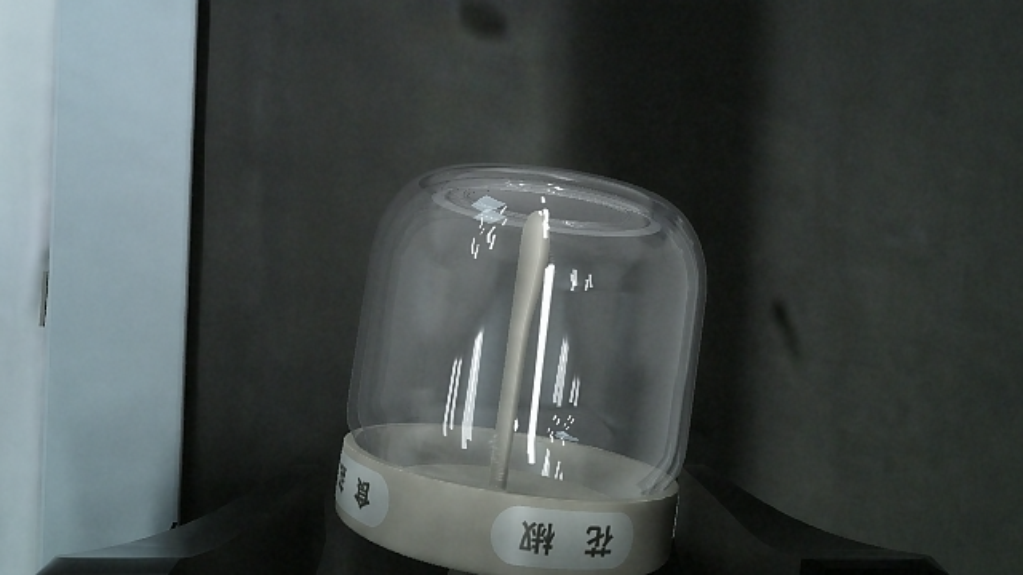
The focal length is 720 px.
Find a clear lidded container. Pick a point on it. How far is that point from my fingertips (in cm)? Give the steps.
Where the fingertips would meet: at (500, 502), depth ≈ 17.4 cm
Clear lidded container: at (552, 305), depth ≈ 13.5 cm
Ahead = object depth − fingertip depth = 13.5 − 17.4 = -3.9 cm
Right of the fingertips ≈ 1.0 cm
Down from the fingertips ≈ -4.9 cm
Straight-line distance = √(ahead² + right² + down²) = √((-3.9)² + 1.0² + (-4.9)²) = 6.3 cm
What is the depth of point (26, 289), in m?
0.156
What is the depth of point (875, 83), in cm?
29.0
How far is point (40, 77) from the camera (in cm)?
15.6
